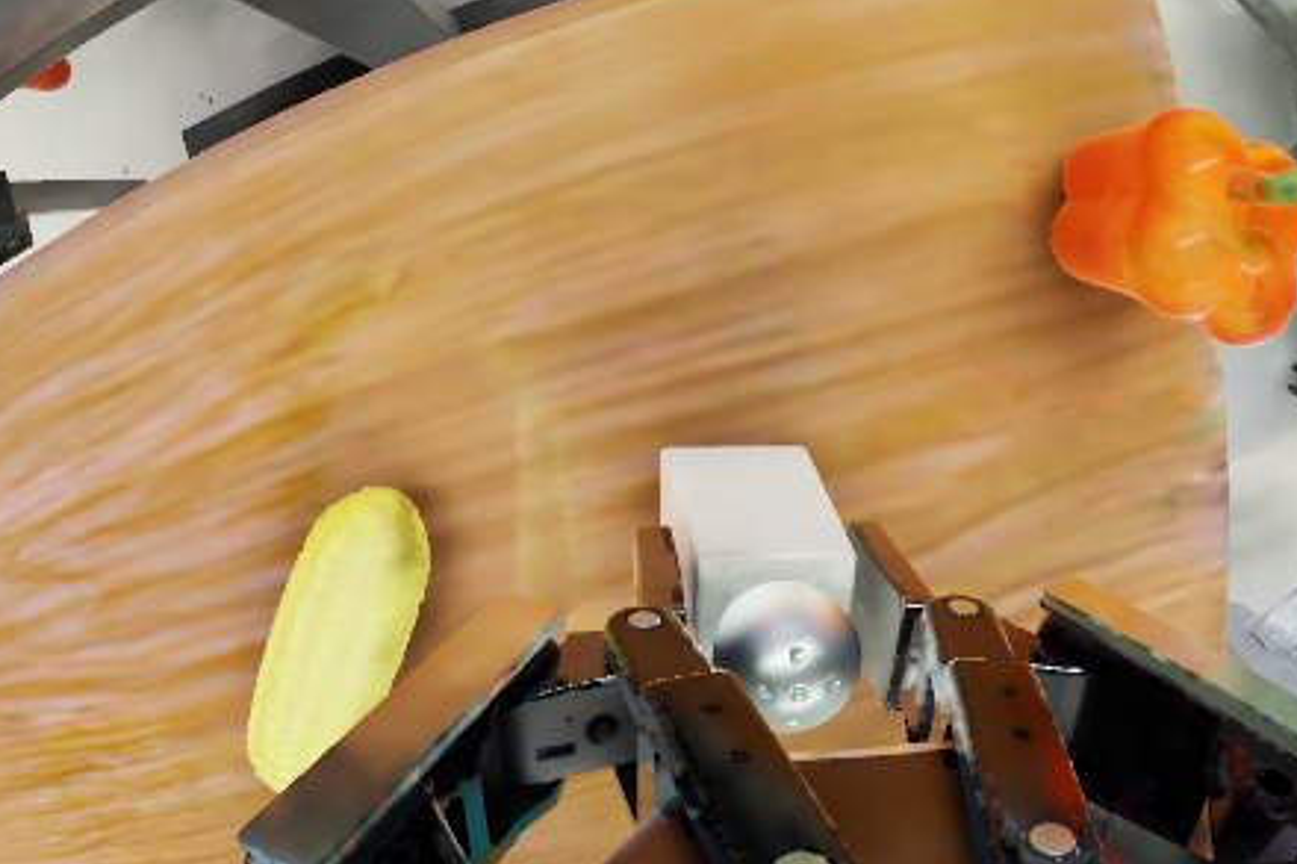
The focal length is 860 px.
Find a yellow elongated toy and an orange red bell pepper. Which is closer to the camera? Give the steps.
Yellow elongated toy: at (302, 694), depth ≈ 18.9 cm
Orange red bell pepper: at (1215, 263), depth ≈ 12.4 cm
Depths: 12.4 < 18.9
Closer to the camera: orange red bell pepper
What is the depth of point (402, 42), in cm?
60.8
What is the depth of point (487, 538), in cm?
20.8
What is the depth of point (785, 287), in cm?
18.4
